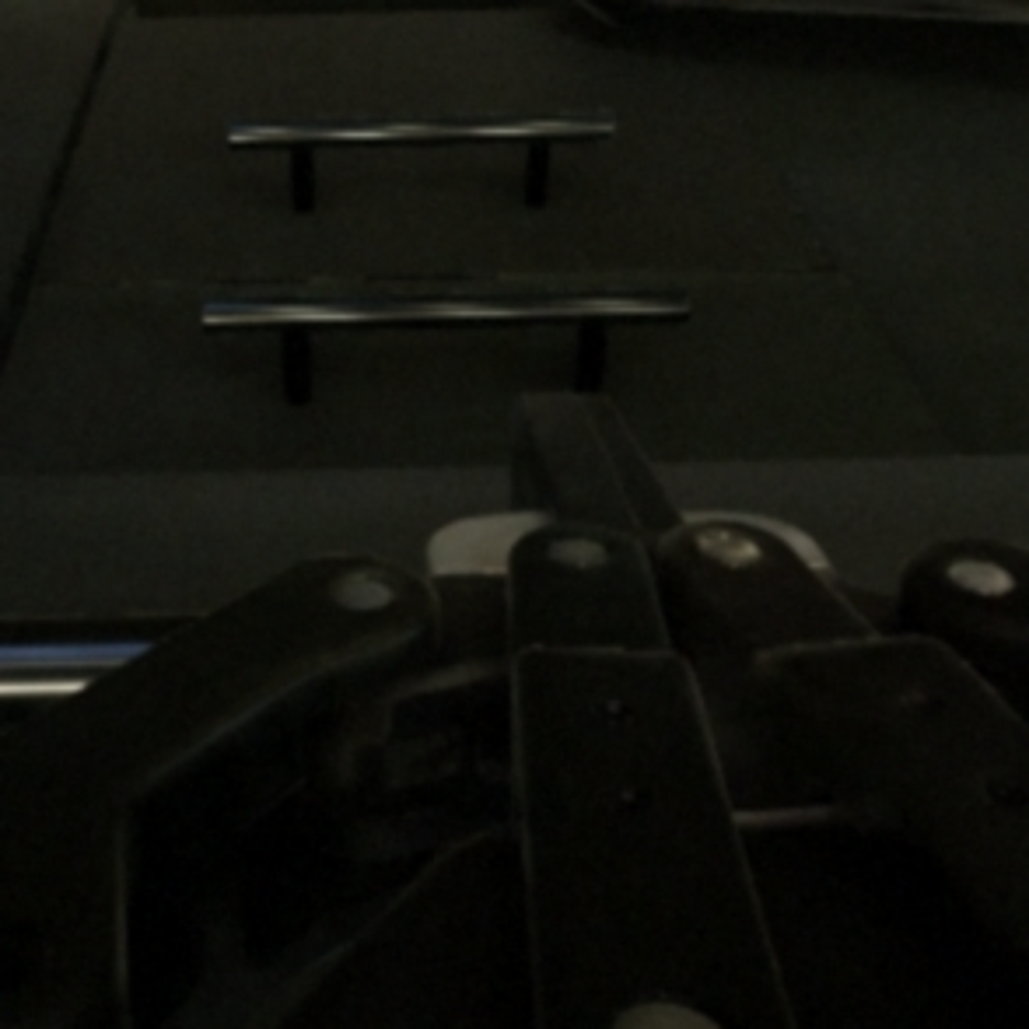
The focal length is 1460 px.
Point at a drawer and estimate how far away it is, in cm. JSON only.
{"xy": [197, 113], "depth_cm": 69.2}
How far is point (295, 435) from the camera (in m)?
0.462
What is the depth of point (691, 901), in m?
0.075
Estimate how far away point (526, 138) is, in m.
0.580
